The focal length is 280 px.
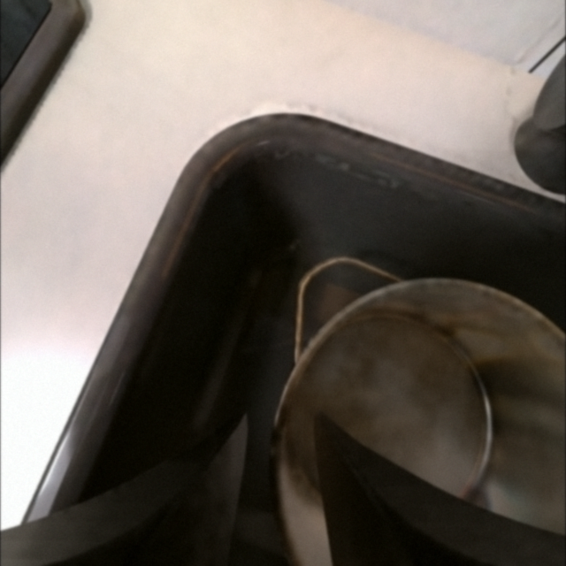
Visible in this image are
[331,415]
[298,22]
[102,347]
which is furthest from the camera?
[331,415]

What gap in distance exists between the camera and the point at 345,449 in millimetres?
66

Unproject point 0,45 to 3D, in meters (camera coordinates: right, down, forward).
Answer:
(-0.091, -0.076, 0.091)

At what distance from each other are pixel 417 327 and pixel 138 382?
0.436ft

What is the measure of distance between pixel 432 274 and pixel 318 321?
60 mm

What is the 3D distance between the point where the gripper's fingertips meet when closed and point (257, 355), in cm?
3.9

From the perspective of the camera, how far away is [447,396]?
0.478ft

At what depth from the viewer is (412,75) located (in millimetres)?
105

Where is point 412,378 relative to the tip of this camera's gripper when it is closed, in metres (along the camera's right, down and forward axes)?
(0.068, -0.003, 0.036)

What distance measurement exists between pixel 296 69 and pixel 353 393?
0.465 ft

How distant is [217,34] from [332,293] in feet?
0.389

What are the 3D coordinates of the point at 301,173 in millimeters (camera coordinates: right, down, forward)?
(7, -40, 103)

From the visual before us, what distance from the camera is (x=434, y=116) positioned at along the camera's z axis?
103mm

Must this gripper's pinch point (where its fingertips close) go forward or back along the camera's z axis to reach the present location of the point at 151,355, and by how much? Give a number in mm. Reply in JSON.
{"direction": "back", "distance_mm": 27}

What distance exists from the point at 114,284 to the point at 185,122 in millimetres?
58

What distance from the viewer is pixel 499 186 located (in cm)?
9.3

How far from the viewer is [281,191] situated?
0.368 ft

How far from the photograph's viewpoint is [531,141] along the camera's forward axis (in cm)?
9.6

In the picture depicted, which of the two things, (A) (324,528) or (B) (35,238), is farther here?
(A) (324,528)

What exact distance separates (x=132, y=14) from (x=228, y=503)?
0.163 metres

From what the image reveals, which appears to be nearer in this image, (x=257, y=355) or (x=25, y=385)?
(x=25, y=385)

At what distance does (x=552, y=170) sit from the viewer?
9.4 cm

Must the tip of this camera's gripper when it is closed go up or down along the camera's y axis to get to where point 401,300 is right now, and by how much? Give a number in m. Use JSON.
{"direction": "up", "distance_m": 0.045}

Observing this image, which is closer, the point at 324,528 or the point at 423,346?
the point at 324,528

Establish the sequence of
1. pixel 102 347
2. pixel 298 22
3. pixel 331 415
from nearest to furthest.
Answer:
pixel 102 347, pixel 298 22, pixel 331 415

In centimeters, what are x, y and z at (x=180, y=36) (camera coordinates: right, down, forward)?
(-3.6, -8.8, 10.1)

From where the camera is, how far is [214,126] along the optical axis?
9.6 centimetres
